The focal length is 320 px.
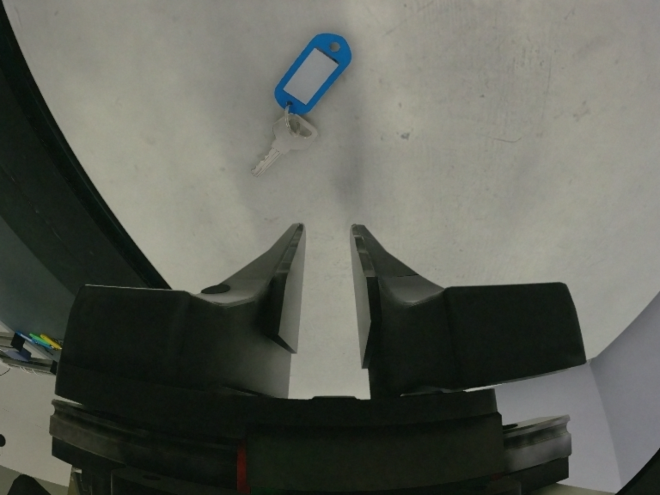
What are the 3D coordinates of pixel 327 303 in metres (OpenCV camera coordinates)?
(-0.002, 0.054, 0.306)

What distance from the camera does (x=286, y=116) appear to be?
0.499 ft

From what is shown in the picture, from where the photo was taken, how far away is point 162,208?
0.214 meters

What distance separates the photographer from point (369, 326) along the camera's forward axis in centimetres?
9.0

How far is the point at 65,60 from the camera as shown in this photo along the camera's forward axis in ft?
0.404

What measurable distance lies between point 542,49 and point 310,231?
0.198 m

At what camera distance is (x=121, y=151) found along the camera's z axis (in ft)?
0.578

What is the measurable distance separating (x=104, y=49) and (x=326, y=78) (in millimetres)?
129

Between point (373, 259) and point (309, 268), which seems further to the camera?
point (309, 268)

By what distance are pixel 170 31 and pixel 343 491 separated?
7.42 inches

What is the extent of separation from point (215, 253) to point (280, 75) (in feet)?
0.506

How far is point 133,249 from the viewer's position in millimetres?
266

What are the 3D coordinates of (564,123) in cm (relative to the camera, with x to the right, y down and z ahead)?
(15.5, -8.2, 16.3)

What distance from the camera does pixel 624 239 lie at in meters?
0.245

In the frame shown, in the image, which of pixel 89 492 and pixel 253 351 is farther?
pixel 89 492

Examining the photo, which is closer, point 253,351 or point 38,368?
point 253,351

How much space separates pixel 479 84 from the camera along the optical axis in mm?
151
